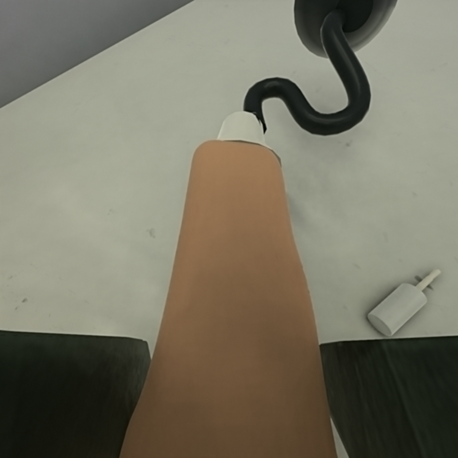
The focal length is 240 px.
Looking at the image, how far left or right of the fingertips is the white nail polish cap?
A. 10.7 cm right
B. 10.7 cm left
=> A
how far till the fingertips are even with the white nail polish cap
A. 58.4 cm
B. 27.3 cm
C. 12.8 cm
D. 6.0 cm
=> D
